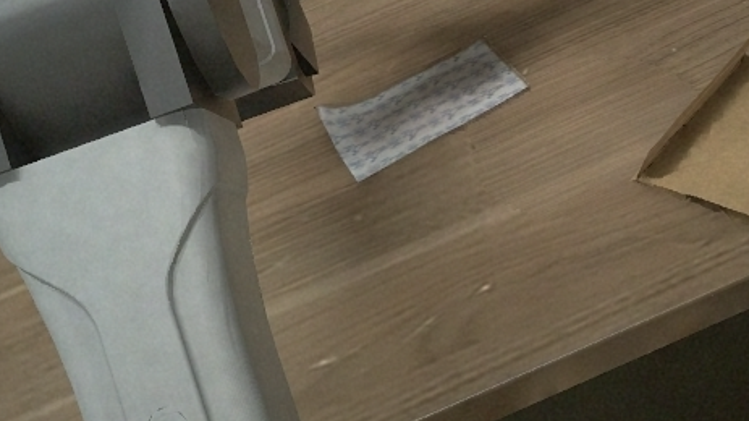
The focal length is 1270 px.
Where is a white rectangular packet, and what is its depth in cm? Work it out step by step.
Pixel: (405, 109)
Edge pixels: (334, 145), (500, 53)
Apparent size = sqrt((500 - 334)**2 + (145 - 53)**2) = 190 px
Actual size ~ 12.3 cm
Depth = focal length * actual size / apparent size = 1270 * 12.3 / 190 = 82.2 cm
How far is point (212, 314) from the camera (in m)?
0.333
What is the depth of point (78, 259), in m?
0.334
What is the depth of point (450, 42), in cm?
84.9
